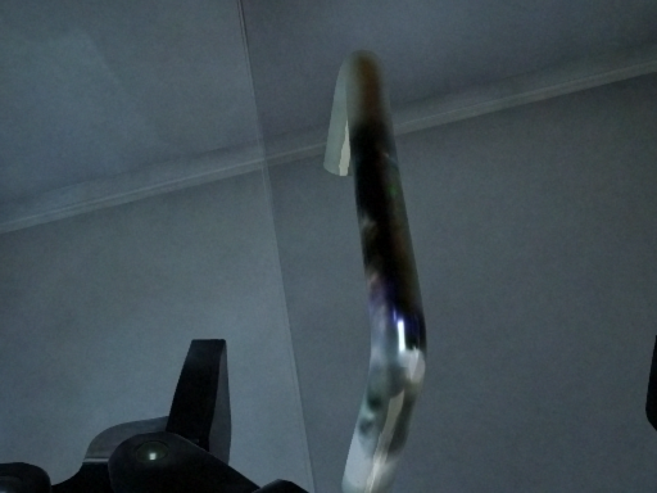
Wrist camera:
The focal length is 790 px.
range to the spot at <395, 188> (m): 0.33
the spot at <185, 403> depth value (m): 0.13
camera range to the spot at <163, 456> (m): 0.11
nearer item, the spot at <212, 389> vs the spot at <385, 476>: spot at <212, 389>
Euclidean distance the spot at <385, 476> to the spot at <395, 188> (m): 0.12
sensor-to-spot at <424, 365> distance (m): 0.29
